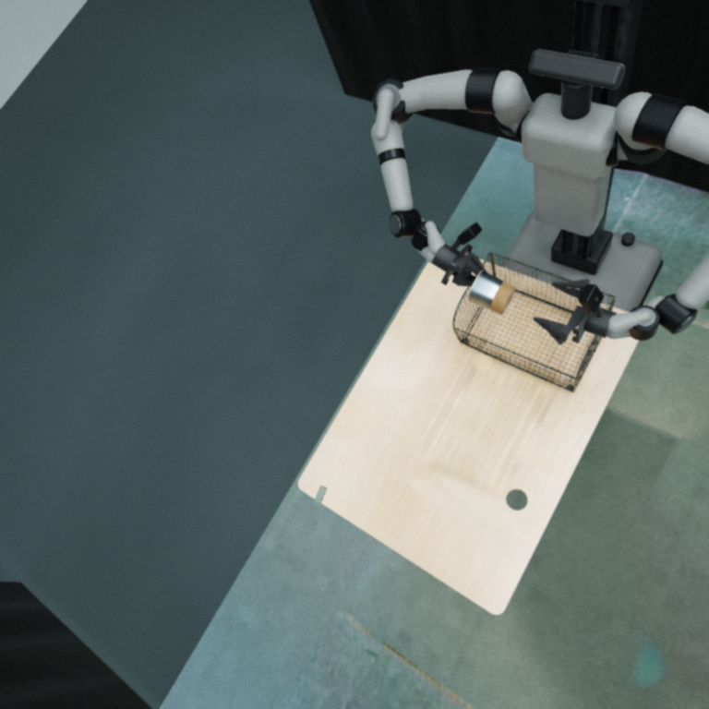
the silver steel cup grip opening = 0.1 metres
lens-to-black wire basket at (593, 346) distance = 1.3 metres
